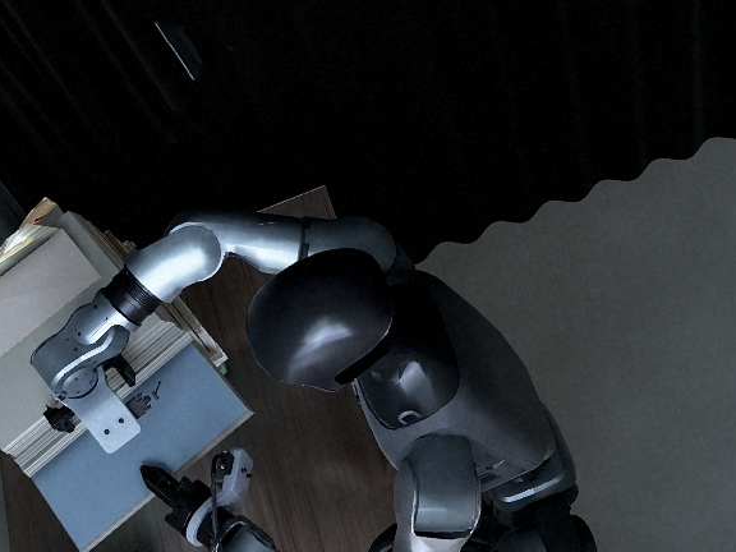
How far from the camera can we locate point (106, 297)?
1.272 meters

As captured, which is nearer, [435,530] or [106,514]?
[435,530]

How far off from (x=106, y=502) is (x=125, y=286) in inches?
12.43

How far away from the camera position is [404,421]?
1.191 metres

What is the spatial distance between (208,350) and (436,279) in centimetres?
40.2

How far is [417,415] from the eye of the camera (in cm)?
118.8

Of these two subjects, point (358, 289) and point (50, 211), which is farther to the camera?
point (50, 211)

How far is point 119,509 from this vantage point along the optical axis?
142.4 centimetres

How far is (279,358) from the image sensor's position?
42.72 inches

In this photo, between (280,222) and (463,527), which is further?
(280,222)

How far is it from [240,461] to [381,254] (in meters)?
0.315

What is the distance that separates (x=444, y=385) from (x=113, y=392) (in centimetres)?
40.0

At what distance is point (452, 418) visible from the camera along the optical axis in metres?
1.187

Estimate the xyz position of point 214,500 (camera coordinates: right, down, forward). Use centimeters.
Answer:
(-17.4, 25.4, 134.7)

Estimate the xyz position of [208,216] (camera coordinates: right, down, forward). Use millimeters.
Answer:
(-170, -64, 1272)

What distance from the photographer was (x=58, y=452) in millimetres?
1474

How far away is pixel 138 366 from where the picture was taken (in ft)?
4.859
